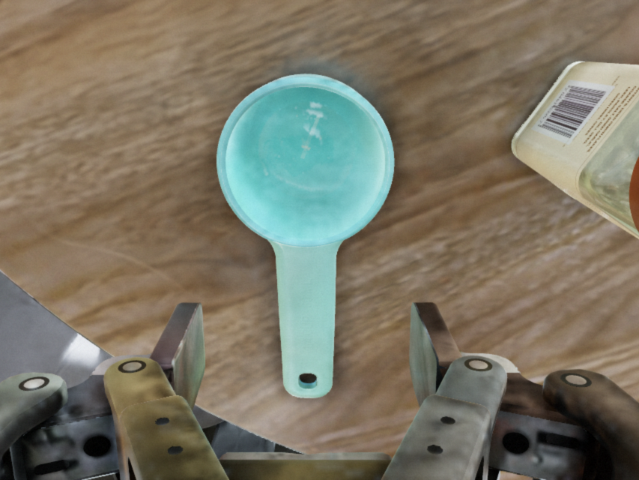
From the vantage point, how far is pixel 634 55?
9.54 inches

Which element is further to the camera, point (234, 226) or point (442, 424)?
point (234, 226)

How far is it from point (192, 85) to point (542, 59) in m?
0.135

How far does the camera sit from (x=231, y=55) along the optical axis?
0.801ft

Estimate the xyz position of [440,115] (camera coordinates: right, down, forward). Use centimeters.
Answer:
(4.8, -4.9, 25.0)

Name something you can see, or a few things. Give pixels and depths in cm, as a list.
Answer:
- teal measuring scoop (327, 184): 25.4 cm

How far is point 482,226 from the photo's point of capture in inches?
10.35

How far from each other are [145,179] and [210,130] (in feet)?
0.112

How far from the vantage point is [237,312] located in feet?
0.905

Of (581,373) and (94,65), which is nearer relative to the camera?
(581,373)

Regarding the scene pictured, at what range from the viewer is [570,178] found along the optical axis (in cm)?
18.9

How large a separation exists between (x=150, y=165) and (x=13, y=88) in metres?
0.061

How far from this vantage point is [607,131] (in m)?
0.182

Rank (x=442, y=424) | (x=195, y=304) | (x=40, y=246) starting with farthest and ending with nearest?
(x=40, y=246), (x=195, y=304), (x=442, y=424)

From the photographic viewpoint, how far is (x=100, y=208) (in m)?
0.263

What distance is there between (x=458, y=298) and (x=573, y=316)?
0.050 m

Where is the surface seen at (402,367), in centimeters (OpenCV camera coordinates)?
(3.7, 5.7, 28.2)

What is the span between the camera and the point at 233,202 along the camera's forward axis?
0.227m
